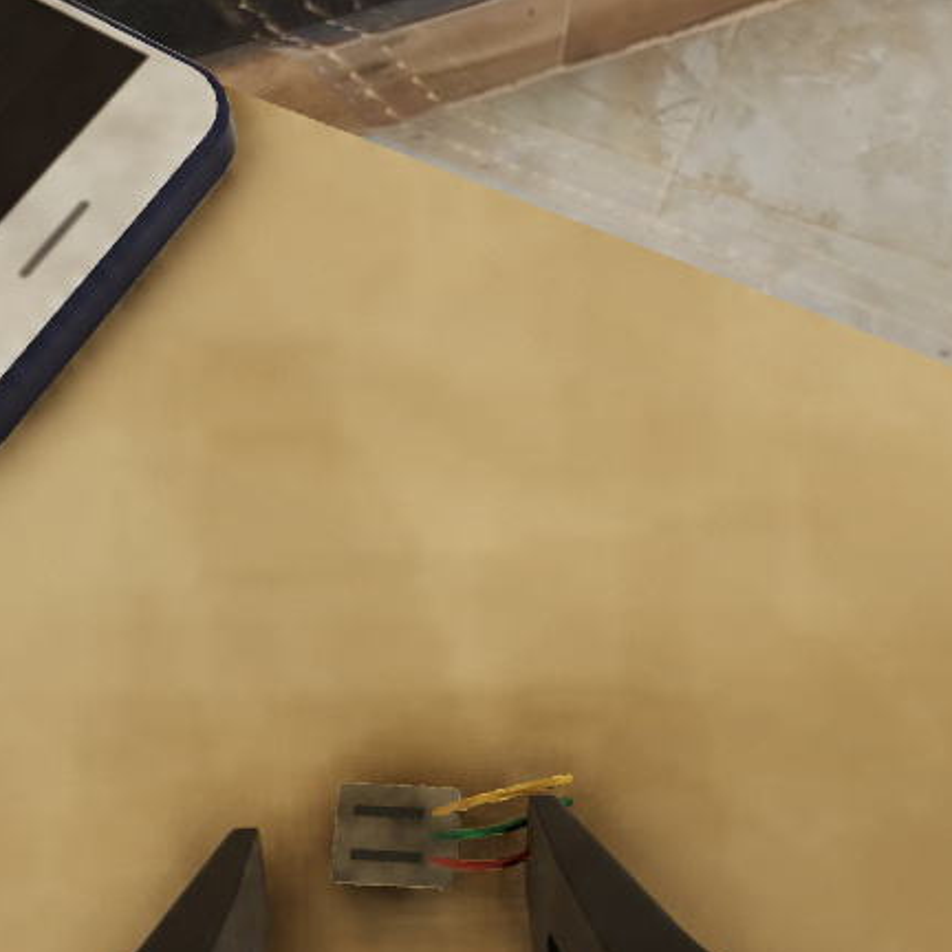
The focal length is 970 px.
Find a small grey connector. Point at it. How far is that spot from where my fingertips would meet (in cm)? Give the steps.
Where the fingertips would meet: pixel (395, 849), depth ≈ 11.4 cm
Small grey connector: pixel (419, 847), depth ≈ 11.0 cm
Ahead = object depth − fingertip depth = 11.0 − 11.4 = -0.4 cm
Right of the fingertips ≈ 0.3 cm
Down from the fingertips ≈ -0.1 cm
Distance = √(ahead² + right² + down²) = √((-0.4)² + 0.3² + (-0.1)²) = 0.5 cm
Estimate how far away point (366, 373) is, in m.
0.140
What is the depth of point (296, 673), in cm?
12.6
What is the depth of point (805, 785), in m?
0.122
